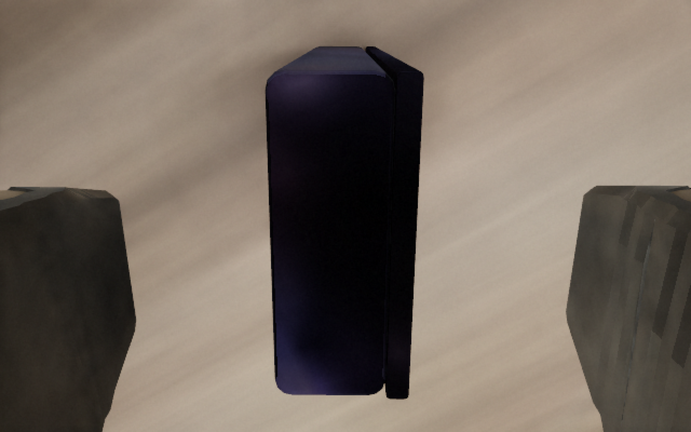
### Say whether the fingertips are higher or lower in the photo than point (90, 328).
Higher

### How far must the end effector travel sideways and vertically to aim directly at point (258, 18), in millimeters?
33 millimeters left, then 34 millimeters up

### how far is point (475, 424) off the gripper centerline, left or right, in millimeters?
59 millimeters right

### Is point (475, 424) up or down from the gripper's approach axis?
Down

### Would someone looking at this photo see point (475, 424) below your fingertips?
Yes

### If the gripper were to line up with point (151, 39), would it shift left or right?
Left

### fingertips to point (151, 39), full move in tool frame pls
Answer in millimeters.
73 millimeters left, then 27 millimeters up, then 136 millimeters forward

